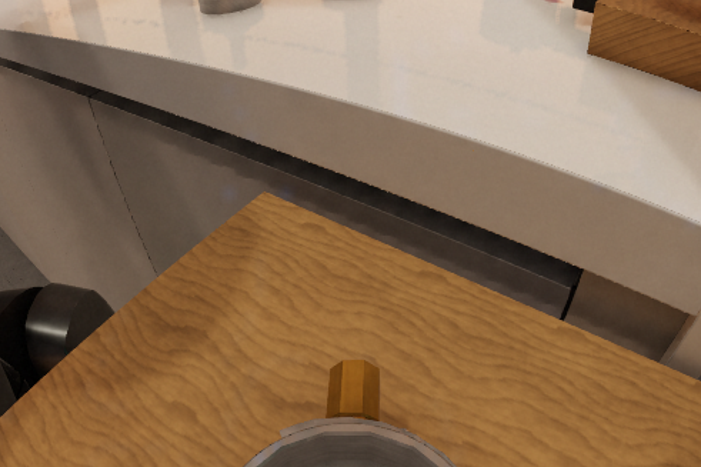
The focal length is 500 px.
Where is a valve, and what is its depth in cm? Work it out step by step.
Pixel: (351, 400)
Edge pixels: (328, 388), (379, 391)
Size in pixels = √((379 − 328)² + (391 − 388)²) = 51 px
Actual size ≈ 1.4 cm
Depth = focal length × actual size ÷ size in pixels = 500 × 1.4 ÷ 51 = 13.7 cm
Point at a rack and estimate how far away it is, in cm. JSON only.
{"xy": [658, 9], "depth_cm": 22.5}
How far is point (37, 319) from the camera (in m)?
0.30
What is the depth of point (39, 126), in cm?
50.7
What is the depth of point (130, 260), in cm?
55.8
